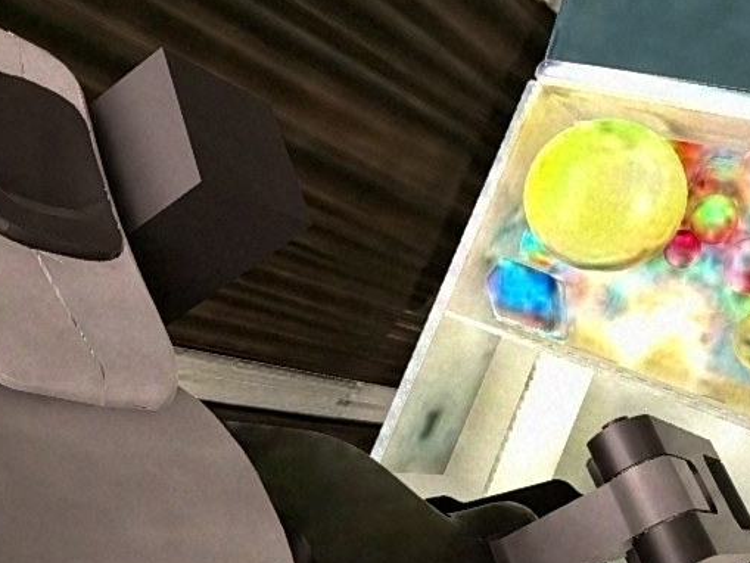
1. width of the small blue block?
1.9 centimetres
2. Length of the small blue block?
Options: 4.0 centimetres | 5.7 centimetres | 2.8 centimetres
2.8 centimetres
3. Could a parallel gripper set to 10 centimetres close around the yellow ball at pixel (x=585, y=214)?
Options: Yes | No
Yes
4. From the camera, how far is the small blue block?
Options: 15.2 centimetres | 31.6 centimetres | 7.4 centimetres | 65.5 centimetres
31.6 centimetres
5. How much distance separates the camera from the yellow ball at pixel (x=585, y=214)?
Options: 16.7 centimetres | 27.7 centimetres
27.7 centimetres
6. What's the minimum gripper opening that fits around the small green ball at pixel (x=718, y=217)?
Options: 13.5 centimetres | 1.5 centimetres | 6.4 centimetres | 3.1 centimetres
1.5 centimetres
